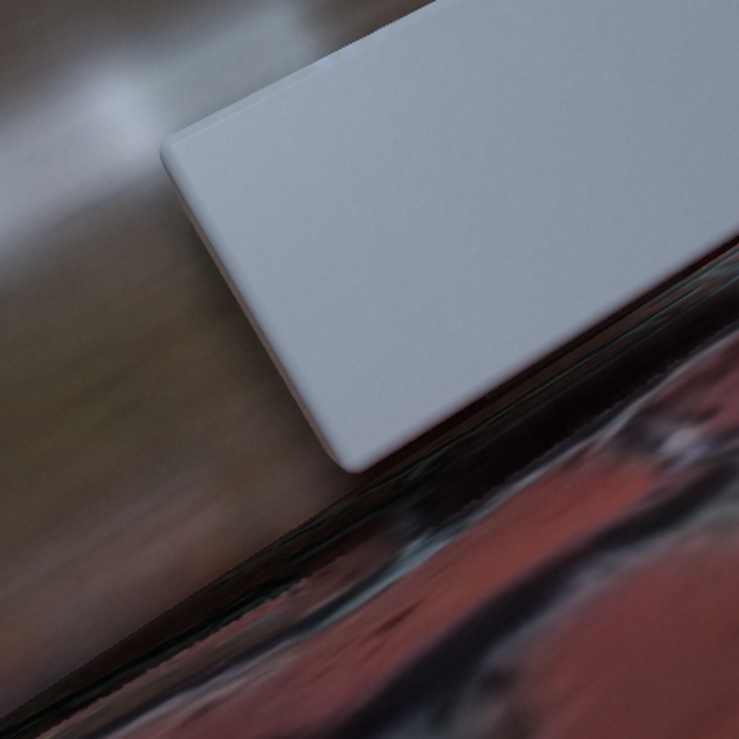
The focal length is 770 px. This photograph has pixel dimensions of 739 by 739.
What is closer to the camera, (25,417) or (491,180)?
(491,180)

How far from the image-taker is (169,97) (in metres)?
0.186

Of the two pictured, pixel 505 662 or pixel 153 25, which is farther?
pixel 153 25

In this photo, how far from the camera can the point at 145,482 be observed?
0.591 feet

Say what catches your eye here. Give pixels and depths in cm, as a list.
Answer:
- white box [419, 189]: 14.3 cm

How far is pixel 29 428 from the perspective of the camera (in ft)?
0.585

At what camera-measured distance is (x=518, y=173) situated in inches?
5.72

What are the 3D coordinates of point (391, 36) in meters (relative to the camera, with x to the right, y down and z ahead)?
(0.004, -0.065, 0.143)

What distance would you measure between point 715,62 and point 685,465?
0.085 m

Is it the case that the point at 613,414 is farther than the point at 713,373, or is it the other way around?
the point at 613,414

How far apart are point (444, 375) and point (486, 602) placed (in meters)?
0.043

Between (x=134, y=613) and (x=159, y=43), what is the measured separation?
0.136m

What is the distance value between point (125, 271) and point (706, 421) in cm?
13.1

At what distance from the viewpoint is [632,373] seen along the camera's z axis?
0.703ft

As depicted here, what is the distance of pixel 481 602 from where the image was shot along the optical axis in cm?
11.6

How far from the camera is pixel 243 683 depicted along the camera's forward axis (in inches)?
6.07

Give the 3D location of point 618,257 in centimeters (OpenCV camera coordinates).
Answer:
(4.9, -2.2, 14.7)

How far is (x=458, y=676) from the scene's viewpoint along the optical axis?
10.2 centimetres
